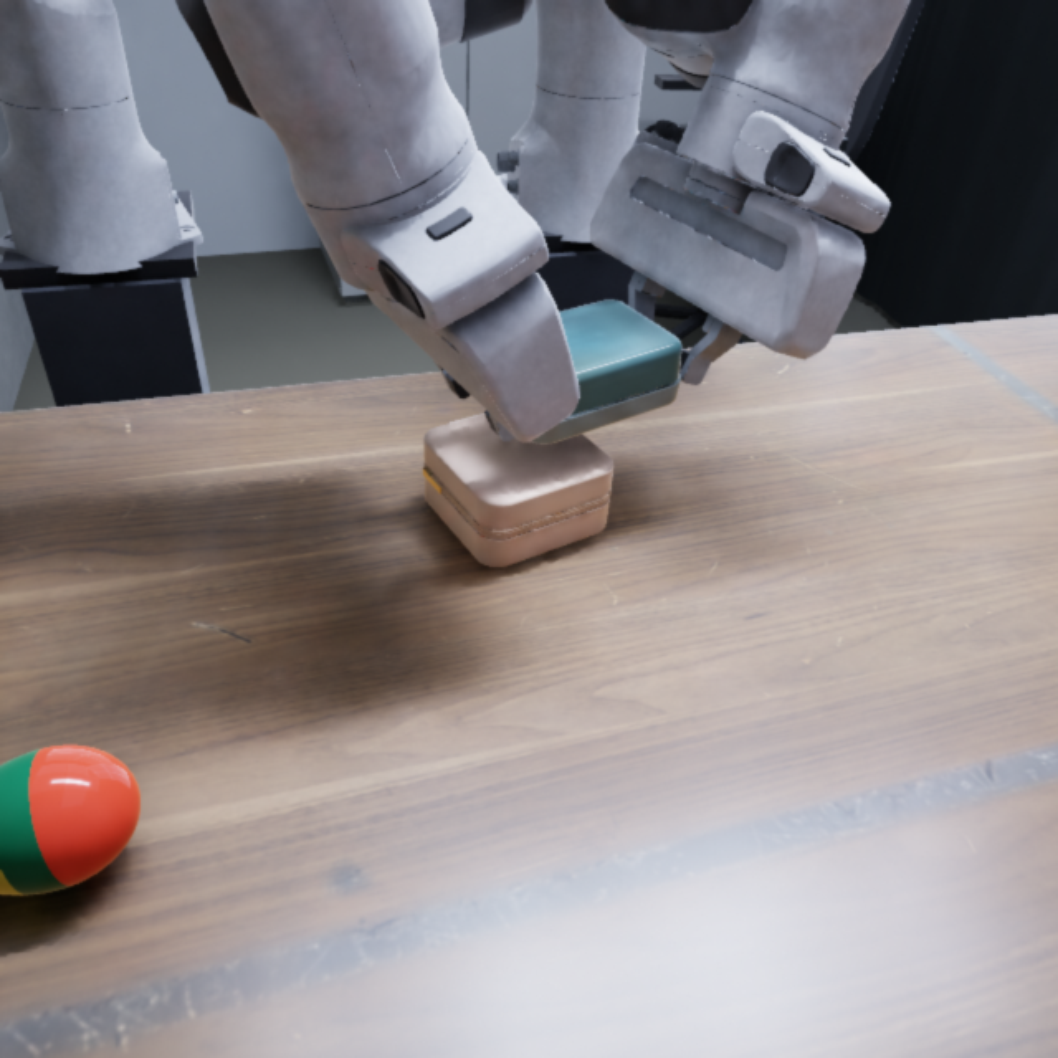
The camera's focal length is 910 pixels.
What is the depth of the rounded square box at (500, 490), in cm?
59.7
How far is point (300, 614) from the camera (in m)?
0.52
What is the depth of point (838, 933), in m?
0.38
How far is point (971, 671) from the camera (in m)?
0.51
